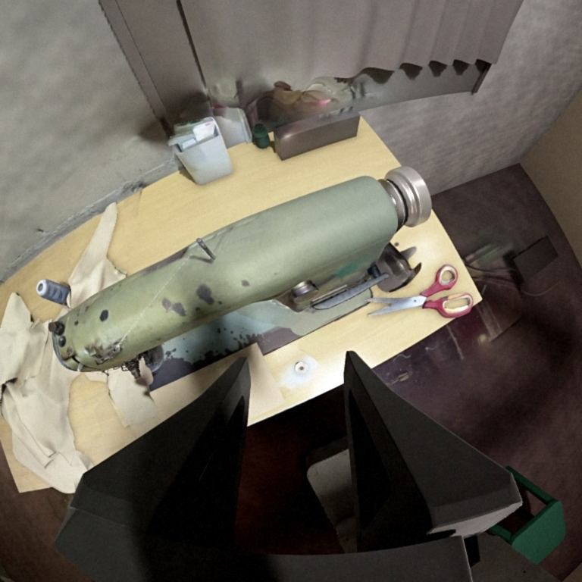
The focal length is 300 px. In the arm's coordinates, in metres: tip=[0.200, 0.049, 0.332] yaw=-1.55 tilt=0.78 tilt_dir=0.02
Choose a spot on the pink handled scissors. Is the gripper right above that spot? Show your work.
Pink handled scissors: at (397, 305)
Spot straight below the gripper: (300, 366)
Offset right in the picture ≈ 0.174 m
Offset up in the picture ≈ 0.104 m
Picture right, in the arm's axes = (cos(yaw), sin(yaw)) = (cos(-1.55), sin(-1.55)) = (0.021, -1.000)
Picture up, in the arm's axes = (-sin(yaw), cos(yaw)) = (1.000, 0.021)
Move = offset right × picture right + offset up × picture up = 0.174 × (0.021, -1.000) + 0.104 × (1.000, 0.021) = (0.108, -0.172) m
Target = tip + move = (0.200, 0.049) + (0.108, -0.172) = (0.308, -0.123) m
Length of the move = √(0.108² + (-0.172)²) = 0.203 m
Lined up (within 0.02 m)? 0.203 ≥ 0.02, so no
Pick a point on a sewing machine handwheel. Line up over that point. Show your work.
Sewing machine handwheel: at (422, 214)
Spot straight below the gripper: (300, 366)
Offset right in the picture ≈ 0.157 m
Offset up in the picture ≈ 0.182 m
Picture right, in the arm's axes = (cos(yaw), sin(yaw)) = (cos(-1.55), sin(-1.55)) = (0.021, -1.000)
Picture up, in the arm's axes = (-sin(yaw), cos(yaw)) = (1.000, 0.021)
Move = offset right × picture right + offset up × picture up = 0.157 × (0.021, -1.000) + 0.182 × (1.000, 0.021) = (0.185, -0.153) m
Target = tip + move = (0.200, 0.049) + (0.185, -0.153) = (0.385, -0.104) m
Length of the move = √(0.185² + (-0.153)²) = 0.240 m
Lined up before moving (within 0.02 m)? 0.240 ≥ 0.02, so no
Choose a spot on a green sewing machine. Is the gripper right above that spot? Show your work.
Green sewing machine: at (266, 250)
Spot straight below the gripper: (300, 366)
Offset right in the picture ≈ -0.035 m
Offset up in the picture ≈ 0.121 m
Picture right, in the arm's axes = (cos(yaw), sin(yaw)) = (cos(-1.55), sin(-1.55)) = (0.021, -1.000)
Picture up, in the arm's axes = (-sin(yaw), cos(yaw)) = (1.000, 0.021)
Move = offset right × picture right + offset up × picture up = -0.035 × (0.021, -1.000) + 0.121 × (1.000, 0.021) = (0.120, 0.038) m
Target = tip + move = (0.200, 0.049) + (0.120, 0.038) = (0.320, 0.087) m
Length of the move = √(0.120² + 0.038²) = 0.126 m
Lined up (within 0.02 m)? 0.126 ≥ 0.02, so no
